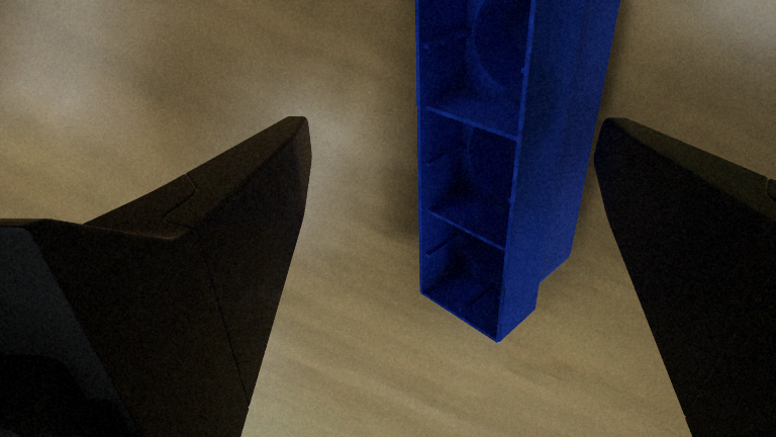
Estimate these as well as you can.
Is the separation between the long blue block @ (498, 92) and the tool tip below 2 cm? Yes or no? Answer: No
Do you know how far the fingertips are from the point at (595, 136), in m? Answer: 0.066 m, roughly.
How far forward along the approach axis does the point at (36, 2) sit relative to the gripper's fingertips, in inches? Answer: Roughly 2.4 in.
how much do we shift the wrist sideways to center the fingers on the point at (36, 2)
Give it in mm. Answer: 122 mm left.
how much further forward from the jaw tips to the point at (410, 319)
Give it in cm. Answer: 4.5 cm from the fingertips.
